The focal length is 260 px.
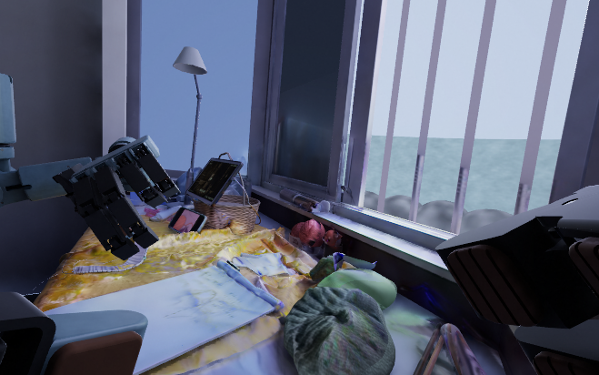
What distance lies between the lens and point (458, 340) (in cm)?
38.4

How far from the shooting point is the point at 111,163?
0.35 m

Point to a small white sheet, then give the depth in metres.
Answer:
(264, 265), 0.637 metres

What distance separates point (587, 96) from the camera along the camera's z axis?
1.221 feet

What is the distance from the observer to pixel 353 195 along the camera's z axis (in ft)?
2.78

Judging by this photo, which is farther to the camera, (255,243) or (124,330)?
(255,243)

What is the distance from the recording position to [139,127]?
1500mm

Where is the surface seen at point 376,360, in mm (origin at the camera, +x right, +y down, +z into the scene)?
(93, 210, 313)

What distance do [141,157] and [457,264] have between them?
0.39 metres

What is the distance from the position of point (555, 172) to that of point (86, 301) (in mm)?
765

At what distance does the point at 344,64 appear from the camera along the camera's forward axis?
33.31 inches

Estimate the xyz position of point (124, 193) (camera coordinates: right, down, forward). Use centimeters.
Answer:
(-21.8, 0.7, 32.1)

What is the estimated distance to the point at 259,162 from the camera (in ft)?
4.72

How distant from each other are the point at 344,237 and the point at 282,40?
39.89 inches

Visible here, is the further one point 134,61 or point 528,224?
point 134,61

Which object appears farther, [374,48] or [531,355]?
[374,48]

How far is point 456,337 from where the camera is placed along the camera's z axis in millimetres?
392

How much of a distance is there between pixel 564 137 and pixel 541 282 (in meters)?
0.50
